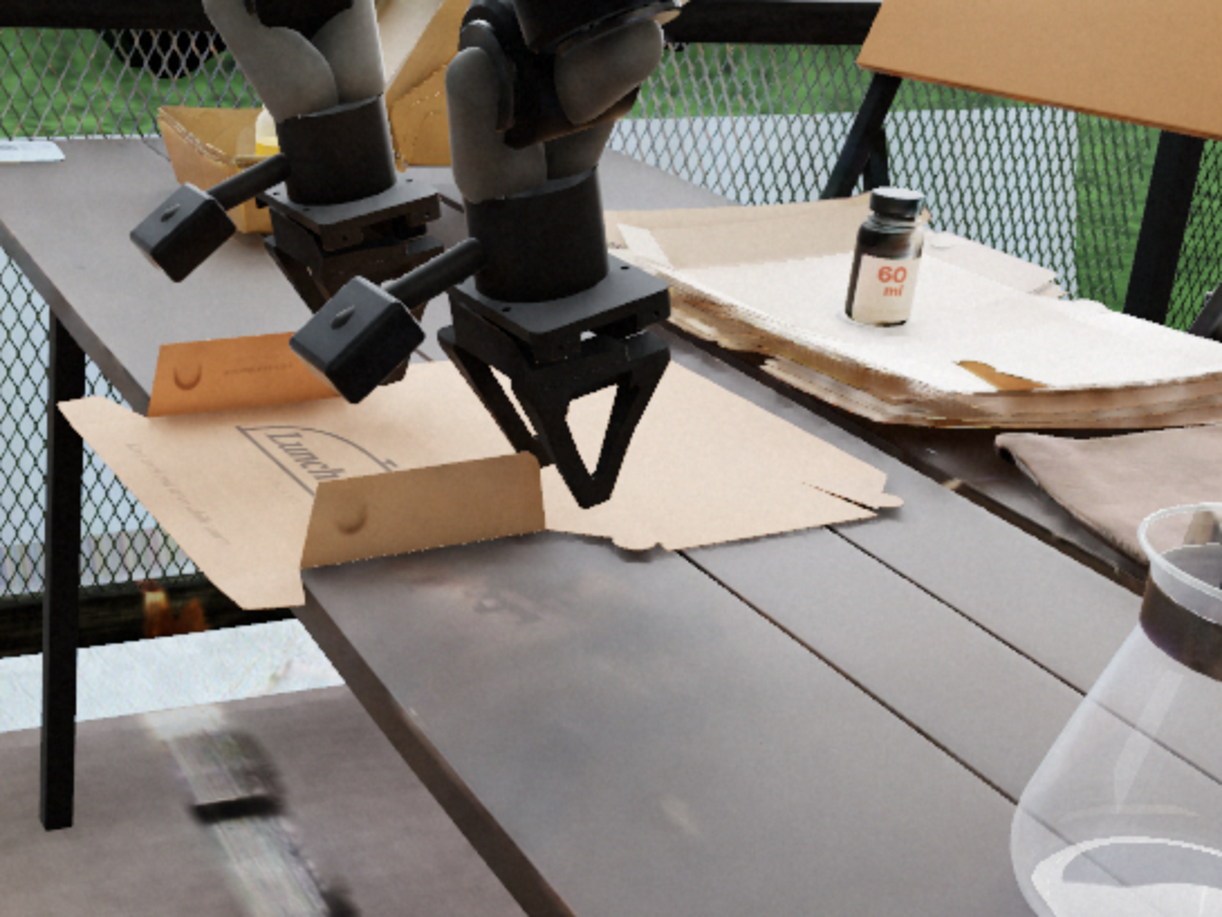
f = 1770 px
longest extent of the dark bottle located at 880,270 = 7 cm
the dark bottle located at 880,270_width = 4 cm
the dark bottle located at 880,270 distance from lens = 107 cm
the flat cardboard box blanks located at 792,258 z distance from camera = 121 cm
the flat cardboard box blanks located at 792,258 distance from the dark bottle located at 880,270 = 15 cm
